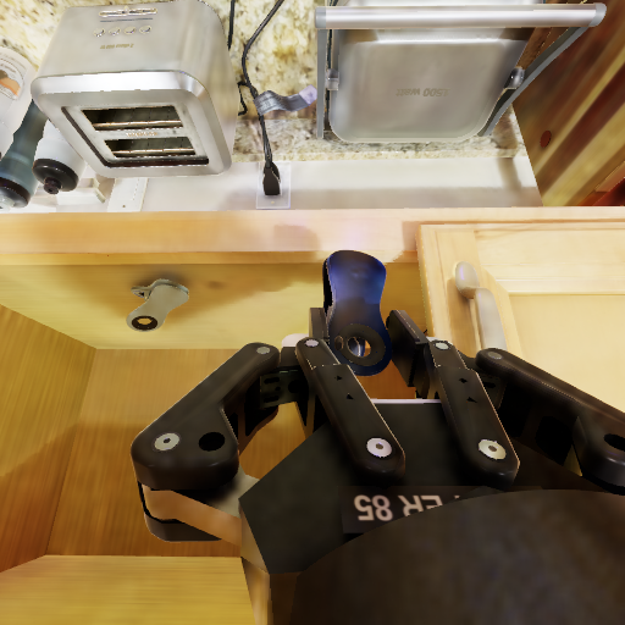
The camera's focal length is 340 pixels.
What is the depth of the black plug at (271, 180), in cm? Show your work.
Actual size ≈ 5.3 cm
Edge pixels: (271, 168), (271, 195)
Apparent size = 195 - 168 = 27 px
Distance = focal length × actual size / apparent size = 340 × 5.3 / 27 = 66.7 cm
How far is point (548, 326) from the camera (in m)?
0.235
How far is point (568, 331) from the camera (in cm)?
23.3
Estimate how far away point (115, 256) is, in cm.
28.9
